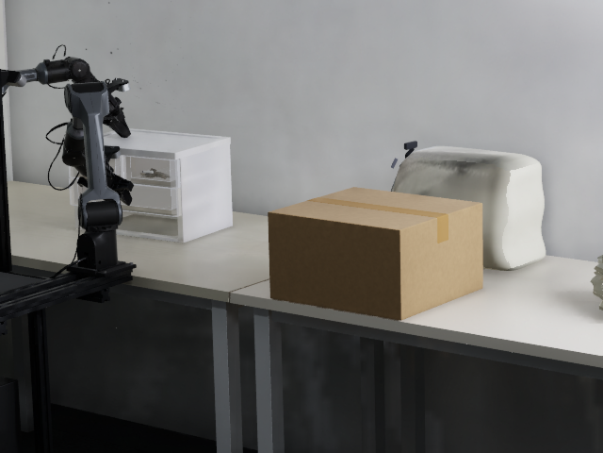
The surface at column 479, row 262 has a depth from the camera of 4.51 m.
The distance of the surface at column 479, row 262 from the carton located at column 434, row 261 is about 0.18 m.
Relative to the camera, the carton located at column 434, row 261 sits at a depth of 4.37 m.
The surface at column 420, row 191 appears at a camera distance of 4.79 m.
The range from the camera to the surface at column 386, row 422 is 5.25 m.
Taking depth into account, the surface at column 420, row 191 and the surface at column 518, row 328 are 0.68 m apart.
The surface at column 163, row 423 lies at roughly 5.75 m from the camera.
